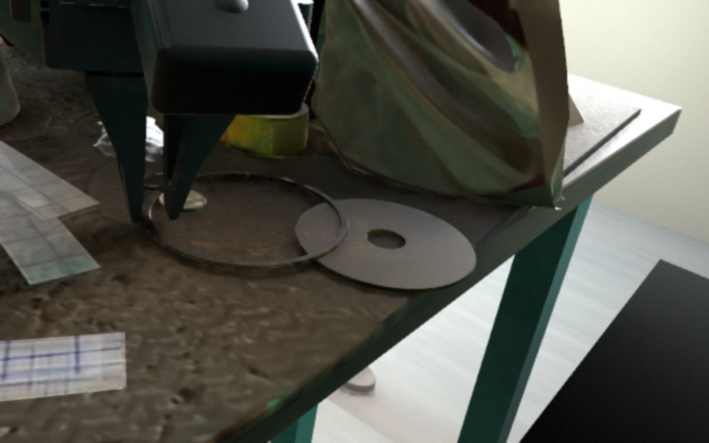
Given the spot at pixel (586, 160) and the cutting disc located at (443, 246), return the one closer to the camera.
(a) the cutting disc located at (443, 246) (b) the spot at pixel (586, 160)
(a) the cutting disc located at (443, 246)
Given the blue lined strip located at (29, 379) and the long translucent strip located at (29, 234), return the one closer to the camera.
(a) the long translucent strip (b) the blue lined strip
(b) the blue lined strip
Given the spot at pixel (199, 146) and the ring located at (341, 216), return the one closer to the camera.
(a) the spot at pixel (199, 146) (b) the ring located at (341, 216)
(a) the spot at pixel (199, 146)
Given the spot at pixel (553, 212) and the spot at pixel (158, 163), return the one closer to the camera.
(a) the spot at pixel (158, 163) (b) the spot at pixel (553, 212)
(a) the spot at pixel (158, 163)
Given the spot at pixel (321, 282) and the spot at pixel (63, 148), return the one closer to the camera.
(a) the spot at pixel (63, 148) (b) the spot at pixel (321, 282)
(b) the spot at pixel (321, 282)
